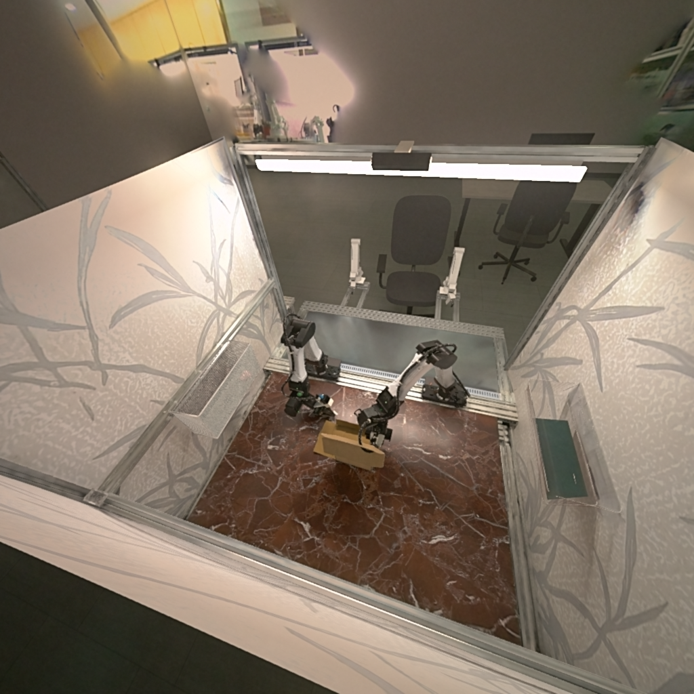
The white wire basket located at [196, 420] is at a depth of 86.7 cm.
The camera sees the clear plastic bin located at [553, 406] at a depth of 85.3 cm.
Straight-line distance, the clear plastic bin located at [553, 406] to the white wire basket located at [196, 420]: 116.1 cm.
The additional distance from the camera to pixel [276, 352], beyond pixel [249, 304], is 31.1 cm.
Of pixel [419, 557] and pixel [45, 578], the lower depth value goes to pixel [419, 557].
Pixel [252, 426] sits 119.8 cm from the camera.
